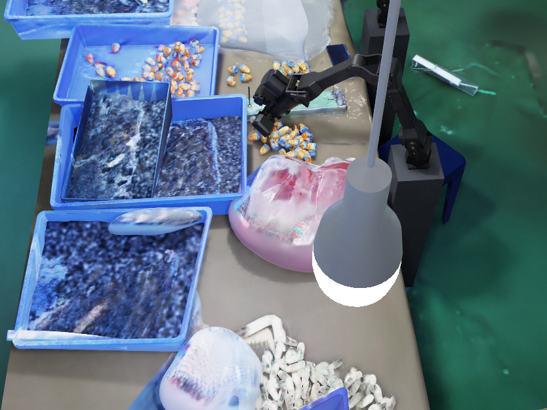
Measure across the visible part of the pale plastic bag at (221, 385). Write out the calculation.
Actual size ≈ 23.0 cm
Edge pixels: (175, 357), (257, 407)
Apparent size = √((257 − 175)² + (407 − 357)²) = 96 px
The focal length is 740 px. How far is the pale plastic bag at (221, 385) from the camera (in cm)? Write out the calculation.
Depth = focal length × actual size / apparent size = 740 × 23.0 / 96 = 177.3 cm
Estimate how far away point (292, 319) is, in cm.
190.9
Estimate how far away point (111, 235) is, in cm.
203.0
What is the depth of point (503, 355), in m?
2.598
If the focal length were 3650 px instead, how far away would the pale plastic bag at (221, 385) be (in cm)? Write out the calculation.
Depth = focal length × actual size / apparent size = 3650 × 23.0 / 96 = 874.5 cm
